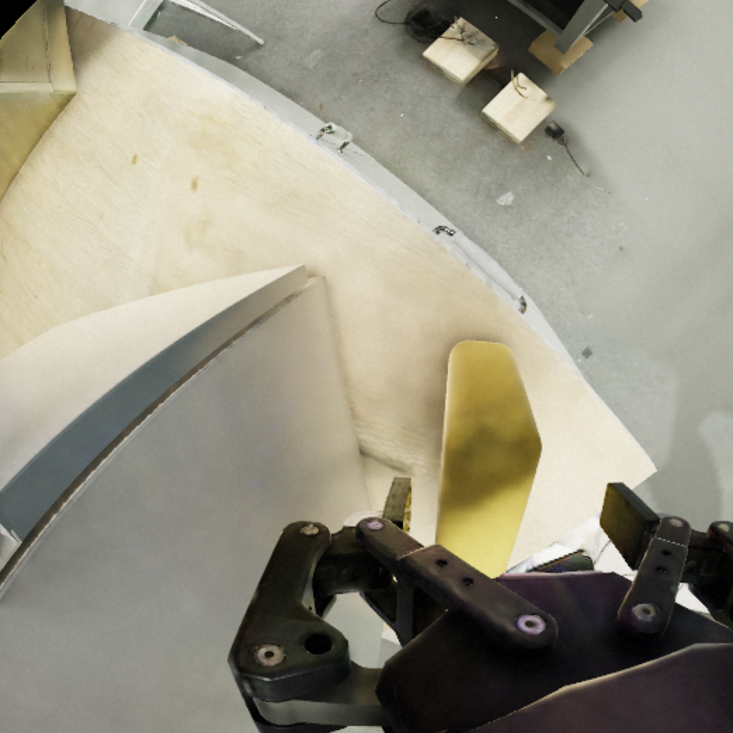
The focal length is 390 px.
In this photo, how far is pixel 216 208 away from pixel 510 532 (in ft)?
1.233

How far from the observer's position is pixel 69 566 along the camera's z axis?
0.086 meters

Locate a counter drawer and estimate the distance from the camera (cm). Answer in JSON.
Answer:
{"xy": [511, 288], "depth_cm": 39.0}

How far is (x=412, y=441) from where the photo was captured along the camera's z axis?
0.404 meters

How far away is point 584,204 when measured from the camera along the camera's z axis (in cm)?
98.1

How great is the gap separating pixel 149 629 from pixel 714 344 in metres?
1.665

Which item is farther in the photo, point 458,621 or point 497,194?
point 497,194

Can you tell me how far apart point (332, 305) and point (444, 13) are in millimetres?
1149

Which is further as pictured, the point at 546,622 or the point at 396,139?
the point at 396,139

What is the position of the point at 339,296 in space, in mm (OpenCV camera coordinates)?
(-26, -64, 353)

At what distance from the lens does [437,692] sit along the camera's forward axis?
1.90 inches

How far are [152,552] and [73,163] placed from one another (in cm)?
48.2

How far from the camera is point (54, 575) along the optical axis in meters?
0.080

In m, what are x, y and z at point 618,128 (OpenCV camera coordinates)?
(0.725, -0.763, 0.846)

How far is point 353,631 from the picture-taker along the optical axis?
1.097ft

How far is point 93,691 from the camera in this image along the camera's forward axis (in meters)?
0.074

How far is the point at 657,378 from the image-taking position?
3.741 ft

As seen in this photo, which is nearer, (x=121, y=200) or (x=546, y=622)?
(x=546, y=622)
